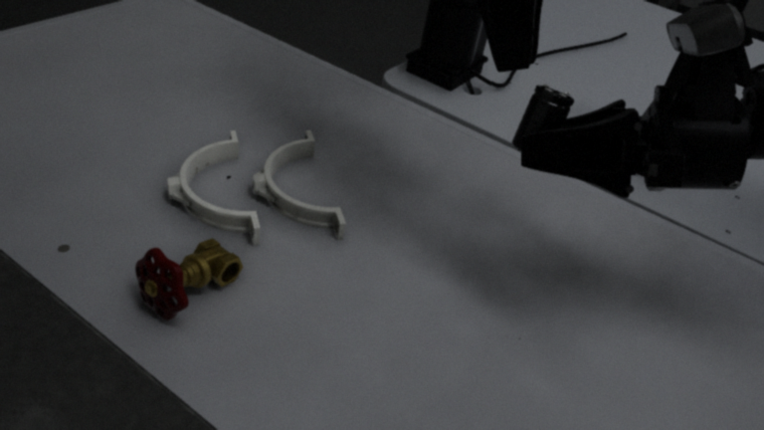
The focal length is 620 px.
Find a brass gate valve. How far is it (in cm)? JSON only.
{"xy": [213, 259], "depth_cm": 46.1}
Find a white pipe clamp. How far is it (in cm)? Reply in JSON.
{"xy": [286, 209], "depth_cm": 54.7}
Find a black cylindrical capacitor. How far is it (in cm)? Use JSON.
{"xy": [552, 107], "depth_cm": 41.3}
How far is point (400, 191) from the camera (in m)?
0.60
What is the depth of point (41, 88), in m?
0.65
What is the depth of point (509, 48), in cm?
40.4
